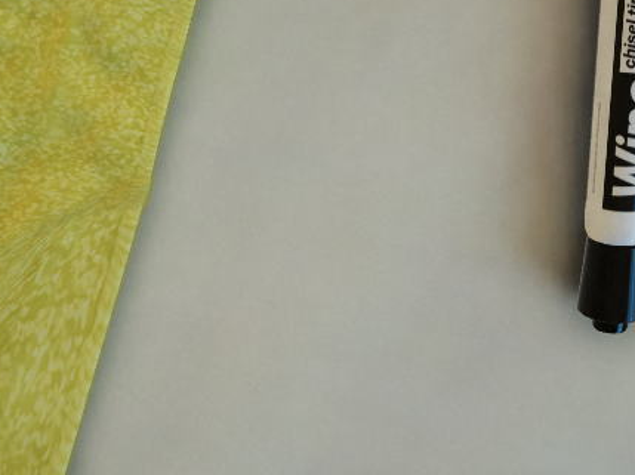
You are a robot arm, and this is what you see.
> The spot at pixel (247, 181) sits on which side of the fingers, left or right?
left
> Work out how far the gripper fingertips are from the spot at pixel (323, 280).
roughly 23.4 centimetres
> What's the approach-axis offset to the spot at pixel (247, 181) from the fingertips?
roughly 18.4 centimetres
